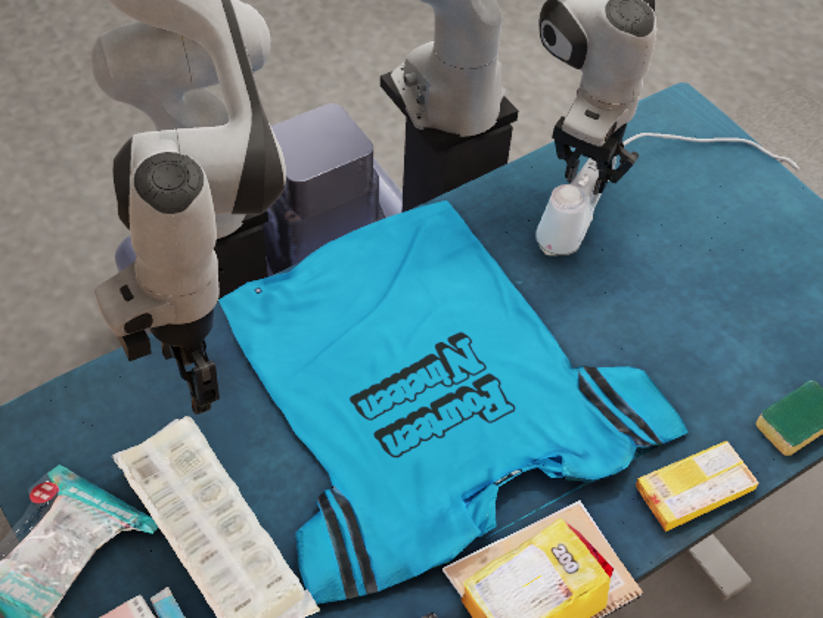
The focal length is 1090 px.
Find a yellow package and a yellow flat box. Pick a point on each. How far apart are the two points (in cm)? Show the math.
Yellow package: at (514, 593), depth ≈ 134.9 cm
Yellow flat box: at (707, 483), depth ≈ 149.9 cm
Offset across the image ≈ 30.8 cm
Depth offset = 149.9 - 134.9 = 15.0 cm
Distance = √(offset across the image² + depth offset²) = √(30.8² + 15.0²) = 34.3 cm
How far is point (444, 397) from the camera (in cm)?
161.1
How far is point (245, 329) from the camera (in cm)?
168.7
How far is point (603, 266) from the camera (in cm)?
176.5
